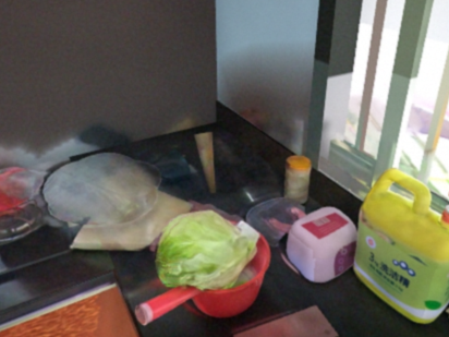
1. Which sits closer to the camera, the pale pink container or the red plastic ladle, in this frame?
The red plastic ladle, it seems.
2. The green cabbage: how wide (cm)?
Just about 20.5cm.
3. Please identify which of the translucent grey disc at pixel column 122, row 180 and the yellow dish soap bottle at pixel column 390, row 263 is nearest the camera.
That's the yellow dish soap bottle.
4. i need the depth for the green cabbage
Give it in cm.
Somewhere near 76.2cm.
